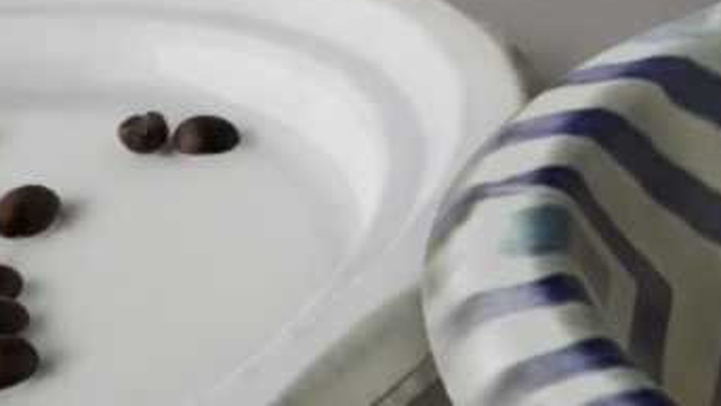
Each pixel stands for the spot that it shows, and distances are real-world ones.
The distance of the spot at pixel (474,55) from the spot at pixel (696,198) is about 2.5 inches.
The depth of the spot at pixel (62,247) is 9.1 inches.
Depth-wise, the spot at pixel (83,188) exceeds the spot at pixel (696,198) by 3.4 inches.
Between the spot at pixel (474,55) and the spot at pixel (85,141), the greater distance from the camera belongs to the spot at pixel (85,141).
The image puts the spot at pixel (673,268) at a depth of 6.2 inches.
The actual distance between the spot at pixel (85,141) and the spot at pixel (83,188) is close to 0.8 inches.
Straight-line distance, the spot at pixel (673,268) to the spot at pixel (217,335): 2.5 inches.
